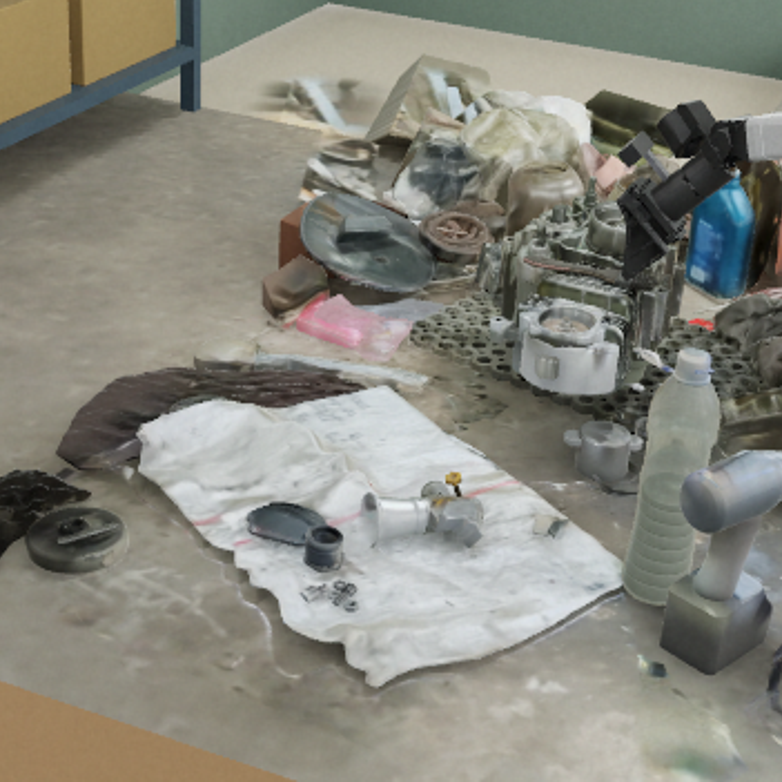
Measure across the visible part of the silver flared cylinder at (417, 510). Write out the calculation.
True size ≈ 15.9 cm
Edges: (361, 510), (482, 510)
Size in pixels = 482 - 361 = 121 px
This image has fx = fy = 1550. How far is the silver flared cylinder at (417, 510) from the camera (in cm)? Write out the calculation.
Depth = focal length · true size / size in pixels = 1550 · 15.9 / 121 = 203.7 cm
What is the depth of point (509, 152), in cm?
287.2
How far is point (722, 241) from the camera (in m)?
2.720
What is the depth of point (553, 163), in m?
2.853
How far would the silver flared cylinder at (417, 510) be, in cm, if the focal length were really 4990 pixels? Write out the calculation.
Depth = focal length · true size / size in pixels = 4990 · 15.9 / 121 = 655.7 cm
